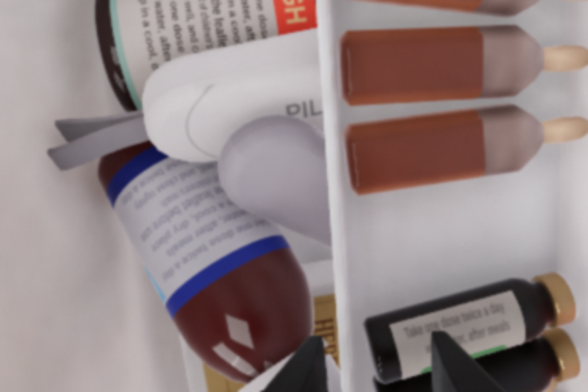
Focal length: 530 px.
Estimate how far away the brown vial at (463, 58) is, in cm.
12.3
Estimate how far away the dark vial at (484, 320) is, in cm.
14.0
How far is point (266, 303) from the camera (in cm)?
15.9
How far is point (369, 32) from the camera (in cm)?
12.1
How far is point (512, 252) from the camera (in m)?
0.153
